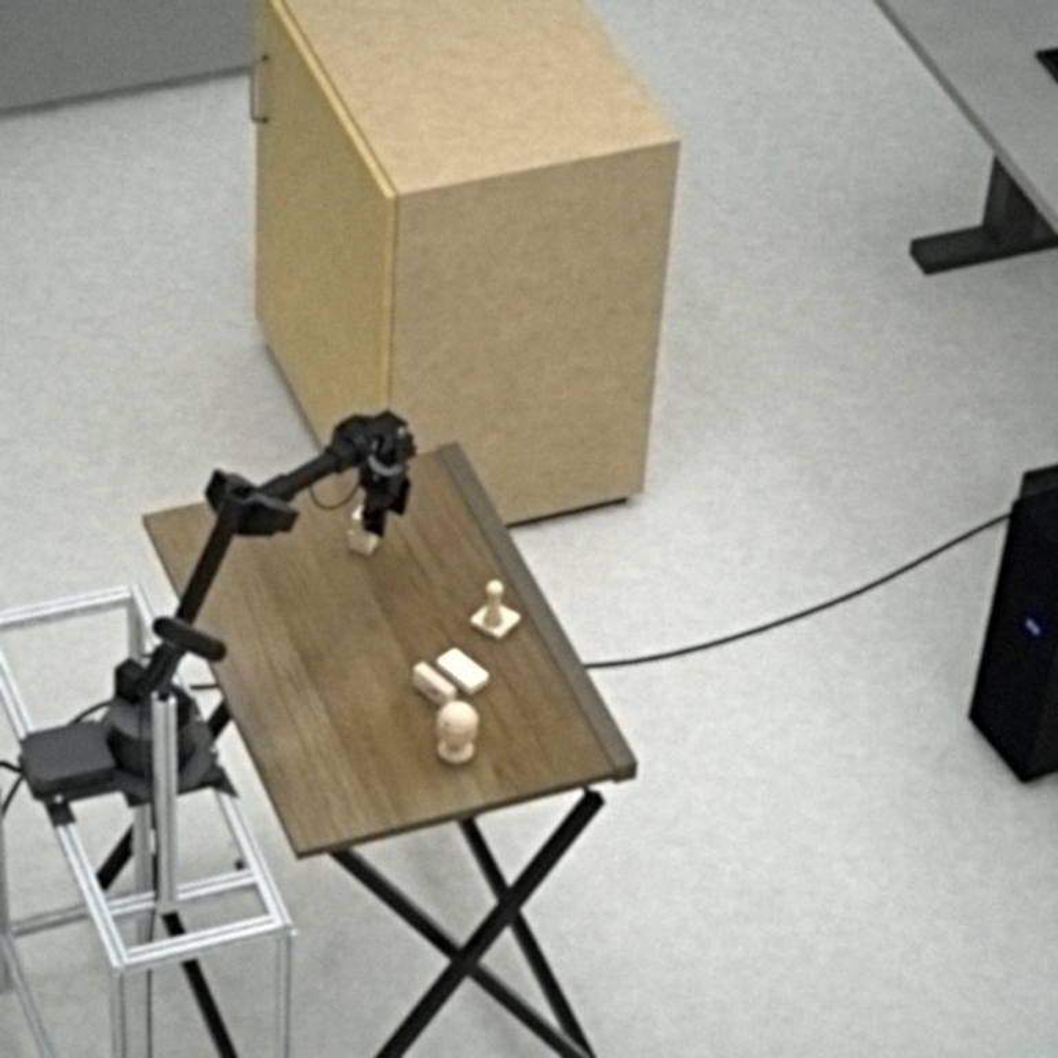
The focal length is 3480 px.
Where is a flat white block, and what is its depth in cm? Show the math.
Location: (458, 666)
Edges: (443, 657), (482, 687)
Span in the image = √((482 − 443)² + (687 − 657)²) = 49 px
Real span ≈ 6.3 cm
Depth = focal length × real span ÷ span in the image = 3480 × 6.3 ÷ 49 = 447.4 cm
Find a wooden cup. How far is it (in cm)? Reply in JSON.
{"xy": [453, 743], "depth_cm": 420.2}
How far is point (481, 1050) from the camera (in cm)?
482.3
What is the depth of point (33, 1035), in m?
4.65
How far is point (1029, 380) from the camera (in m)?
5.96
